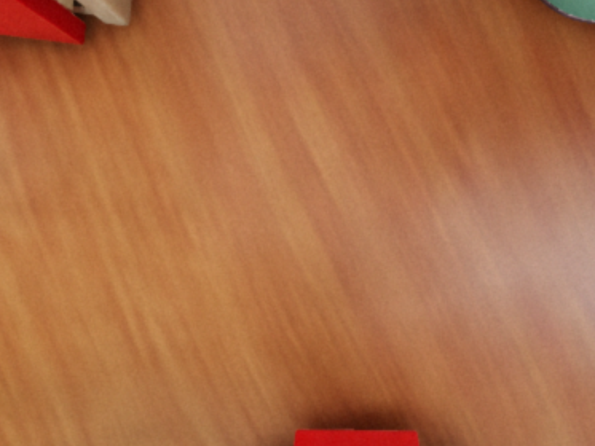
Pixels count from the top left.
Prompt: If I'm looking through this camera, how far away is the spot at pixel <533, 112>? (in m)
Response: 0.130

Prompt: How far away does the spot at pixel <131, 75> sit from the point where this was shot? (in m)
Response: 0.150

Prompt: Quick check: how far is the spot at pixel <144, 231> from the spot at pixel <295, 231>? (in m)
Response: 0.056

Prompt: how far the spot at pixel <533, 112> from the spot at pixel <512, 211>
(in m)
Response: 0.037

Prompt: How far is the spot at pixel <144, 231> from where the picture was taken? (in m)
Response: 0.150

